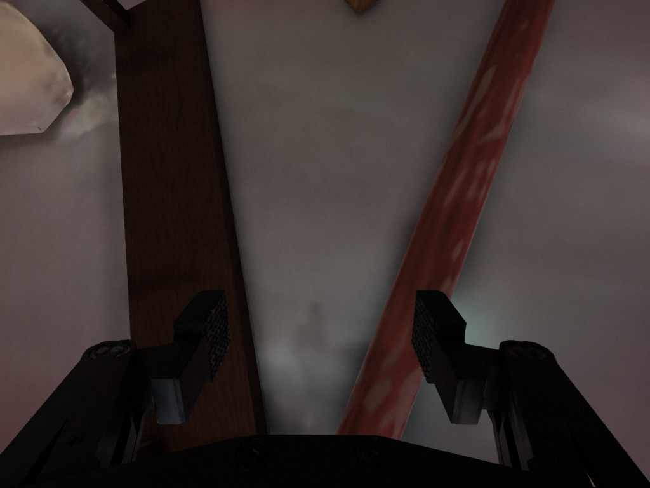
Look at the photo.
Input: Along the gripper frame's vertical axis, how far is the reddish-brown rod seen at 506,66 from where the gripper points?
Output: For the arm to point straight at the reddish-brown rod seen at 506,66, its up/down shift in the gripper's frame is 8.8 centimeters up.
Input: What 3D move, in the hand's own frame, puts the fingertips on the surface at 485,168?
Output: Using the gripper's own axes, the move from the fingertips to the surface at 485,168 is 9.2 centimeters to the right, 3.2 centimeters up and 10.8 centimeters forward.
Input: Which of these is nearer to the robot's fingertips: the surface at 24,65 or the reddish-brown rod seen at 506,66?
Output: It's the reddish-brown rod seen at 506,66.
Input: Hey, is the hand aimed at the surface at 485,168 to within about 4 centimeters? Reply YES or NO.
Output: NO
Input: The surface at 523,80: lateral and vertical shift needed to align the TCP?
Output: Slide 11.9 centimeters to the right and 8.0 centimeters up.
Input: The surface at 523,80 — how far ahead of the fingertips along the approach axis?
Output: Close to 13.4 centimeters.
